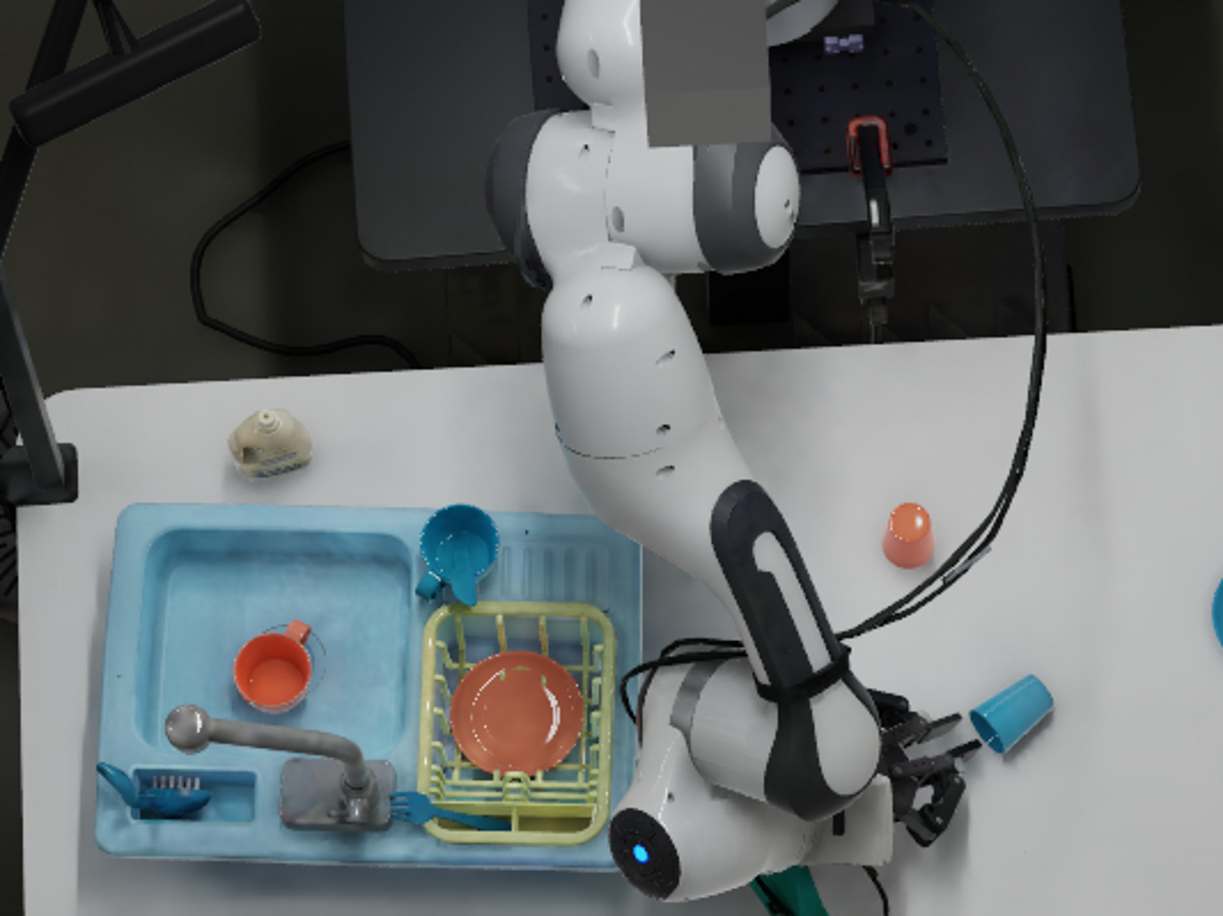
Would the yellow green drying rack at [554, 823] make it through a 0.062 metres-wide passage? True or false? false
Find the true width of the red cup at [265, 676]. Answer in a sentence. I'd put it at 0.06 metres.
